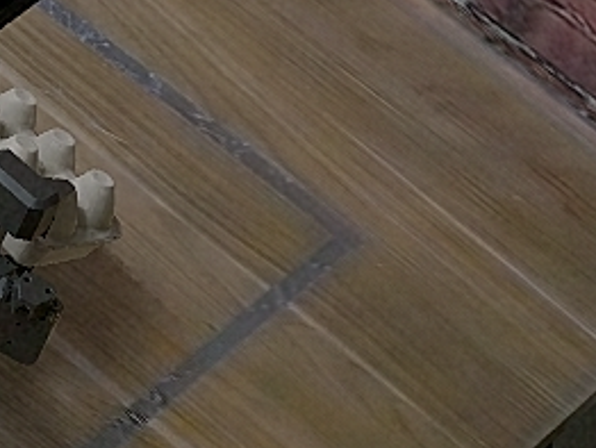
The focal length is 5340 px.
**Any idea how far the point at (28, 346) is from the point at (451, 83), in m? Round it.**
Close to 0.6 m.

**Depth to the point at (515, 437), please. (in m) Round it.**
4.1 m, roughly.

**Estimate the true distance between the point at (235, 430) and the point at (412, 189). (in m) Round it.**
My estimate is 0.3 m.

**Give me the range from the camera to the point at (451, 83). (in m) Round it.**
The camera is 4.4 m from the point at (451, 83).

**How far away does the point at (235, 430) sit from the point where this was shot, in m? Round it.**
About 4.1 m from the camera.

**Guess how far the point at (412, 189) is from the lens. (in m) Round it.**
It's 4.3 m away.

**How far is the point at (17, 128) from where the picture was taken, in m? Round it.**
Around 4.1 m.

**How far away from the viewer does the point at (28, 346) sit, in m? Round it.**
3.9 m, roughly.

